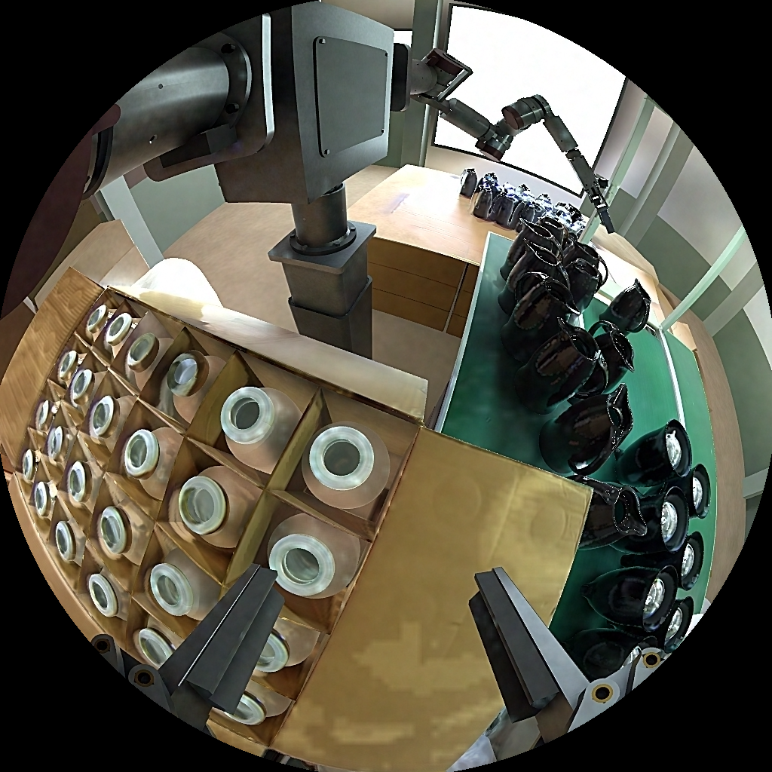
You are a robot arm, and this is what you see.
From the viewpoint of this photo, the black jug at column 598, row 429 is 34.5 cm away.
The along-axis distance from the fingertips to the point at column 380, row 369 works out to 31.3 cm.
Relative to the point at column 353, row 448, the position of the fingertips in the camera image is lower.
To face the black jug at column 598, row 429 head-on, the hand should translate 35.6 cm to the right and 0.7 cm up.
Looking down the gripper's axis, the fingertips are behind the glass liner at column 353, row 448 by 26.8 cm.
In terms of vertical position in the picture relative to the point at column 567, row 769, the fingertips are further up.
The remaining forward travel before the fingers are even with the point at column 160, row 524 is 8.3 cm.
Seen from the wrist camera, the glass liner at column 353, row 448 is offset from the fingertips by 4.1 cm to the left.
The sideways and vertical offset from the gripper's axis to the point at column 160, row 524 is 22.8 cm to the left and 6.1 cm down.
